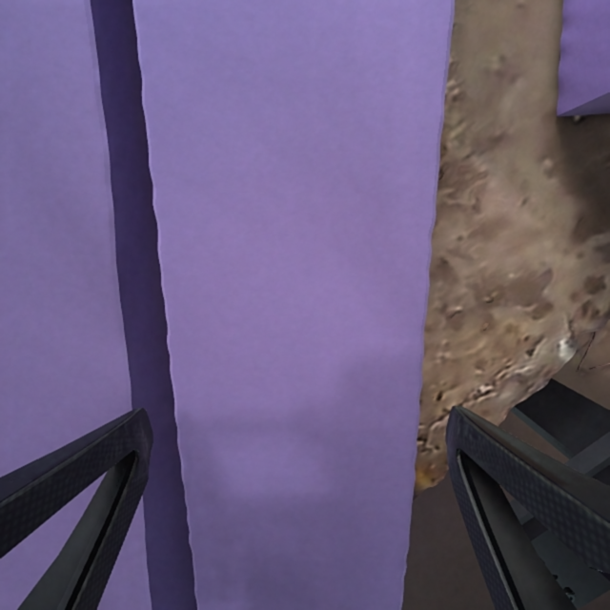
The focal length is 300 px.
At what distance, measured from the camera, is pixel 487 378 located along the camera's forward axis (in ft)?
0.593

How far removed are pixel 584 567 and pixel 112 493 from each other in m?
0.287

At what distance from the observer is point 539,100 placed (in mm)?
149

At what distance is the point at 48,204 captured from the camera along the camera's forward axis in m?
0.102

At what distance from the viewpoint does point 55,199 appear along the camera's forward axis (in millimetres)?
102

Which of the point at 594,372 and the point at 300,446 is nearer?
the point at 300,446

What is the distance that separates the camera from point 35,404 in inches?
4.62

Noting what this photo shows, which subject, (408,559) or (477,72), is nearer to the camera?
(477,72)

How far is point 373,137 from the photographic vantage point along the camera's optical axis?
0.314 feet

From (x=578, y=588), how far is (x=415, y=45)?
324 mm

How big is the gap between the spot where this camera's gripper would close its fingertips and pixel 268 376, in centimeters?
2.4

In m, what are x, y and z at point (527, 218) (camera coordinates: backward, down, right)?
(-0.161, -0.047, 0.120)

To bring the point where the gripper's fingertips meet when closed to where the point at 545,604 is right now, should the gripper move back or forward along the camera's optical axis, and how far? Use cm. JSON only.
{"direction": "back", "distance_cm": 3.0}

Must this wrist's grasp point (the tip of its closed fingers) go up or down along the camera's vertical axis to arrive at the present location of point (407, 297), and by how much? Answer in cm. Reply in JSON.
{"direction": "up", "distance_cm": 4.1}

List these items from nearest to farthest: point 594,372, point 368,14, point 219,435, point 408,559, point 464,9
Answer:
point 368,14, point 219,435, point 464,9, point 594,372, point 408,559

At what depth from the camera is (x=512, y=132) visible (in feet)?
0.499

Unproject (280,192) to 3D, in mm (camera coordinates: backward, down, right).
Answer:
(-99, -38, -8)

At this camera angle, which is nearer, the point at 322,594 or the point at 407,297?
the point at 407,297

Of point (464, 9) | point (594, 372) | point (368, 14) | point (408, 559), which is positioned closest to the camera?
point (368, 14)

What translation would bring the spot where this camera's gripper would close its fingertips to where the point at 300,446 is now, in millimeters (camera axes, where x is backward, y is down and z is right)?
(-25, 19, 1)

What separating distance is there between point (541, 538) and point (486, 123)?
0.251 m

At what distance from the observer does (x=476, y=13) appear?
0.464 feet

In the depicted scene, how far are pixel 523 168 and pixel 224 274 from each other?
163 mm

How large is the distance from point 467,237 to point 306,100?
11.6 cm

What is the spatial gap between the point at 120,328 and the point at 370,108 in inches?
4.56

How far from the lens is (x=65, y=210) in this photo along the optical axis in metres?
0.103

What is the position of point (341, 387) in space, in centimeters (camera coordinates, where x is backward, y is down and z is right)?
(-11.5, 3.2, 1.4)
